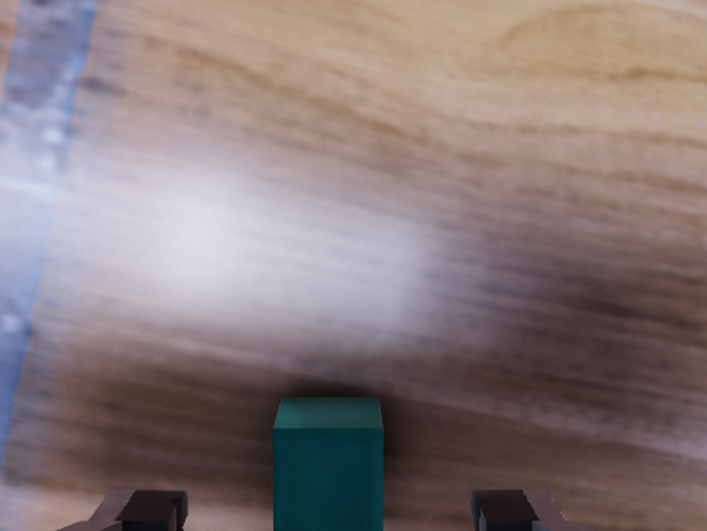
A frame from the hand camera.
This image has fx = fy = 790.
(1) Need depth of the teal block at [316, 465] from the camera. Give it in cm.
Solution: about 18.2 cm
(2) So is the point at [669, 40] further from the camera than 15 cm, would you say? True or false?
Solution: true
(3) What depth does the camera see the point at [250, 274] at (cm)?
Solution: about 20.2 cm
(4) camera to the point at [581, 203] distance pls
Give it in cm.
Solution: about 20.0 cm
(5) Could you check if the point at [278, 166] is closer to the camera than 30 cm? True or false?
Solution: true
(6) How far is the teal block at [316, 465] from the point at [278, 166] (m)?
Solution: about 0.072 m
